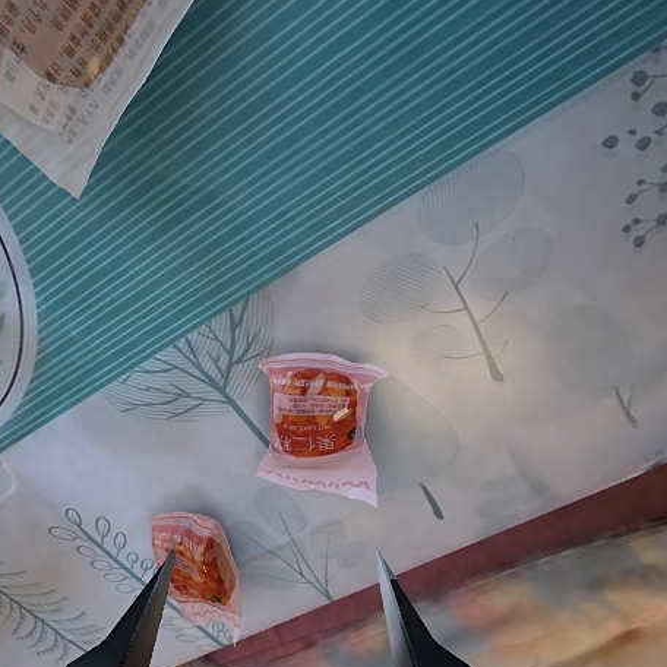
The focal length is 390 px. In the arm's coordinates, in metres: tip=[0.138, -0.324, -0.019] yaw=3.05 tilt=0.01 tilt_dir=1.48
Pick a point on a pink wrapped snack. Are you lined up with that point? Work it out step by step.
Pink wrapped snack: pixel (318, 461)
Going straight down, the gripper lands at: (281, 424)
Error right in the picture: about 0.018 m
Error up in the picture: about -0.023 m
Picture right, in the arm's axes = (cos(yaw), sin(yaw)) = (cos(3.05), sin(3.05)) = (-0.996, 0.091)
Picture up, in the arm's axes = (-sin(yaw), cos(yaw)) = (-0.091, -0.996)
Move = error right * picture right + error up * picture up = 0.018 * (-0.996, 0.091) + (-0.023) * (-0.091, -0.996) = (-0.016, 0.025) m
Goal = tip + move = (0.138, -0.324) + (-0.016, 0.025) = (0.122, -0.299) m
Length of the move = sqrt((-0.016)^2 + 0.025^2) = 0.030 m
Lined up (within 0.02 m)? 0.030 >= 0.02, so no
